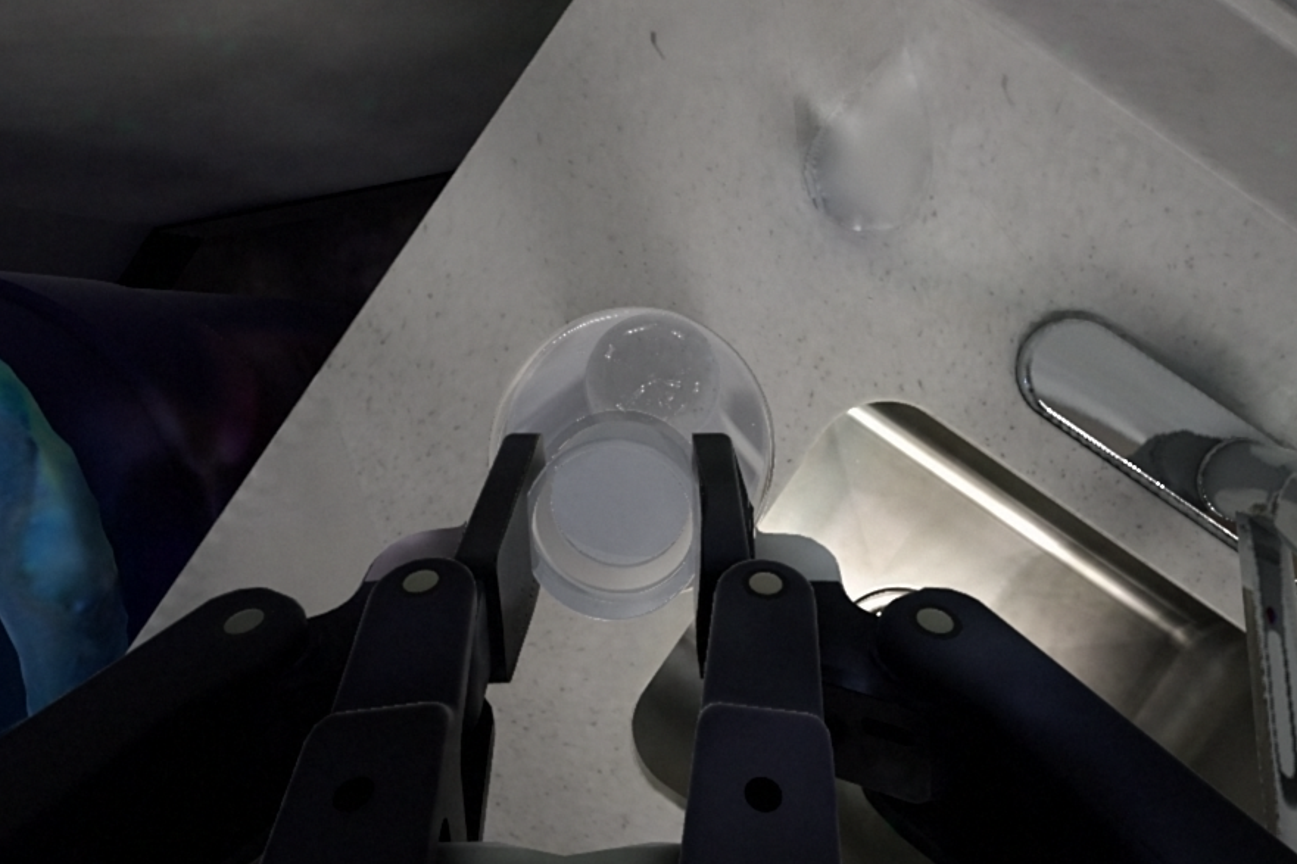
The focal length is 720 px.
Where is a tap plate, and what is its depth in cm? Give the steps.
Pixel: (1175, 426)
Endpoints: (1116, 469), (1180, 376)
Size in the image = sqrt((1180 - 1116)^2 + (469 - 376)^2) = 113 px
Actual size ≈ 6.0 cm
Depth = focal length * actual size / size in the image = 720 * 6.0 / 113 = 38.2 cm
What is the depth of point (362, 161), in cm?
99.2
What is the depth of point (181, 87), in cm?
64.8
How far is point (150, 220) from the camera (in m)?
1.096
